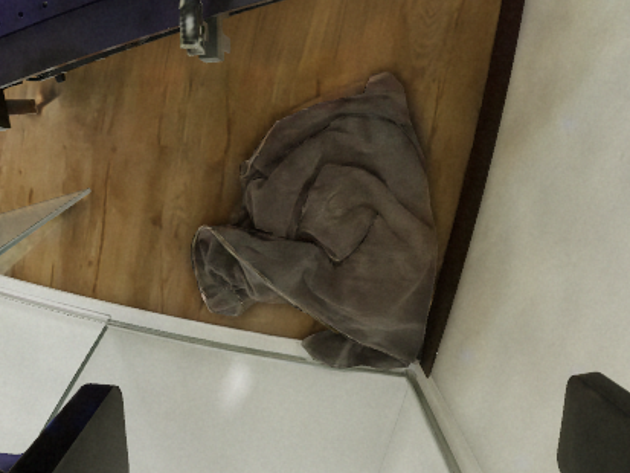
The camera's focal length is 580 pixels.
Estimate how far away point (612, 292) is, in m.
0.67
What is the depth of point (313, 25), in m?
1.23
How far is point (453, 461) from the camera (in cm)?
97.1
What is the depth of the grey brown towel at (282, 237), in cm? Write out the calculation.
Real size ≈ 55.2 cm
Endpoints: (190, 253), (431, 213)
Apparent size = √((431 − 190)² + (253 − 213)²) = 244 px
Distance = focal length × real size / apparent size = 580 × 55.2 / 244 = 131.2 cm
